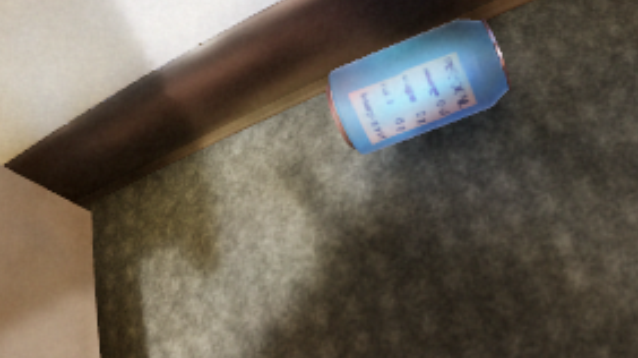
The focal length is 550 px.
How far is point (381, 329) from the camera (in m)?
0.352
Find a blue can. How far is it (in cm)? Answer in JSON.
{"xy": [435, 78], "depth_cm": 34.5}
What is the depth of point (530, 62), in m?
0.386
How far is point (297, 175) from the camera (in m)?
0.434
